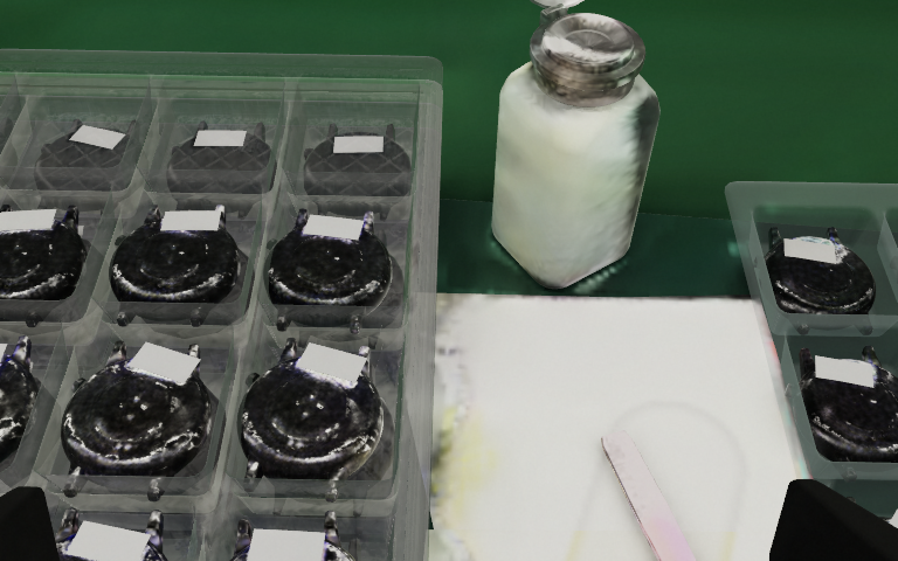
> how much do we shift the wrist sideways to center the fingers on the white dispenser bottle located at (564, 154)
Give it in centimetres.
Roughly 5.0 centimetres right.
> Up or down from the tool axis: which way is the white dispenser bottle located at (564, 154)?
It's down in the gripper's frame.
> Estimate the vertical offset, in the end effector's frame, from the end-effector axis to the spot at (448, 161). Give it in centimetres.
It's 8.4 centimetres down.
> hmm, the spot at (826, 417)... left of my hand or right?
It's right for the spot at (826, 417).
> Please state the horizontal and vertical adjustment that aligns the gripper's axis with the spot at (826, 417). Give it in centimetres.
Aligning the claw with the spot at (826, 417) in the end effector's frame takes 14.2 centimetres right and 12.2 centimetres down.
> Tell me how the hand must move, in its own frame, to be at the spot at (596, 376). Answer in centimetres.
Go 6.6 centimetres right, 12.3 centimetres down and 20.3 centimetres forward.
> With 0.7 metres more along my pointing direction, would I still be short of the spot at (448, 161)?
No
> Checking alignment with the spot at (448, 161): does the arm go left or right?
The answer is right.
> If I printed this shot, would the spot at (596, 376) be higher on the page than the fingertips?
Yes.
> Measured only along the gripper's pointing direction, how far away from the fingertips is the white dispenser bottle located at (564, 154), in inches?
8.6 inches more.
